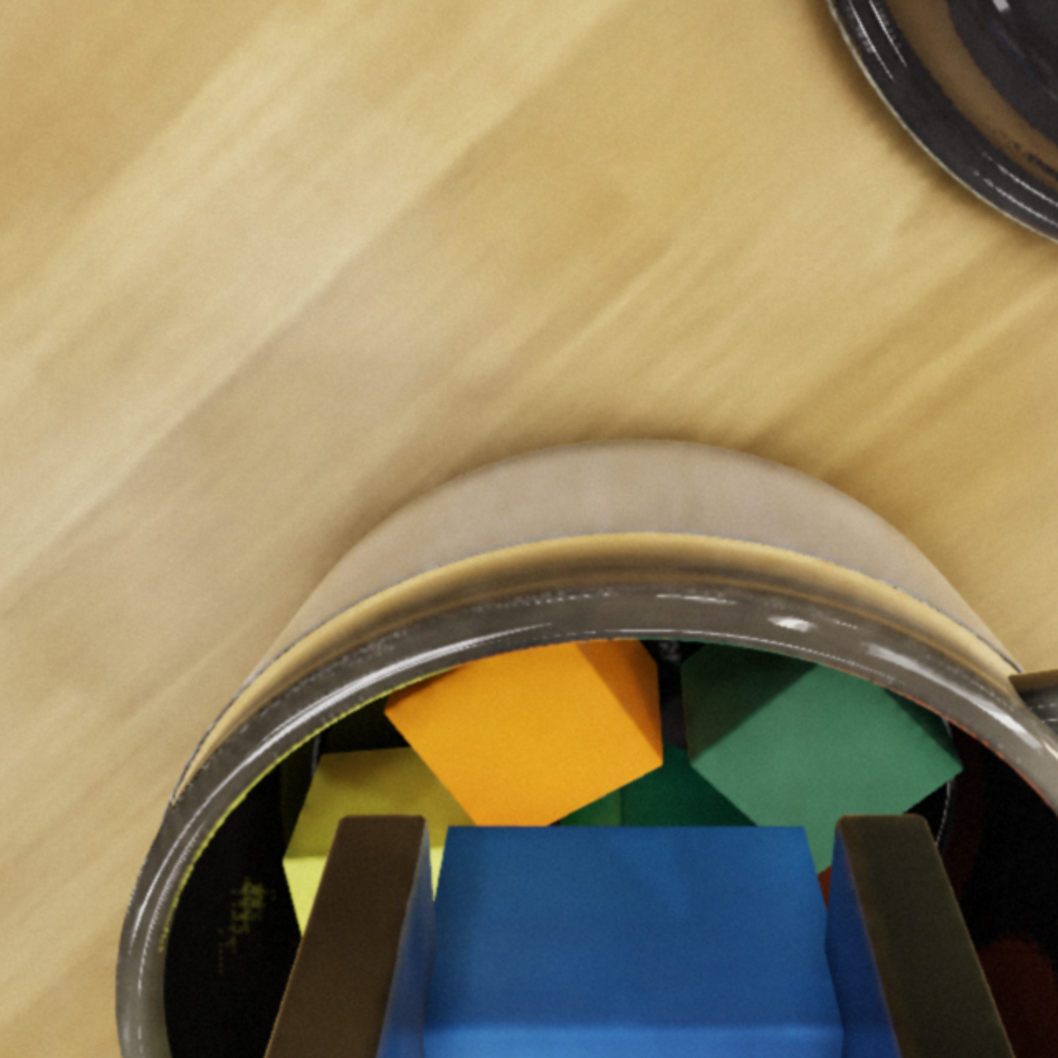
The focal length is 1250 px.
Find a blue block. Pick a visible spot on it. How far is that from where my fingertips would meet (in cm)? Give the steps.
Where the fingertips would meet: pixel (632, 917), depth ≈ 10.9 cm
Blue block: pixel (629, 1034), depth ≈ 10.1 cm
Forward = object depth - fingertip depth = 10.1 - 10.9 = -0.8 cm
Right of the fingertips ≈ 0.0 cm
Down from the fingertips ≈ 0.7 cm
Total distance = sqrt(forward^2 + right^2 + down^2) = sqrt((-0.8)^2 + 0.0^2 + 0.7^2) = 1.1 cm
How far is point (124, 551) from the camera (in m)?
0.185
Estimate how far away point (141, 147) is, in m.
0.162
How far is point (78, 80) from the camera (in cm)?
15.8
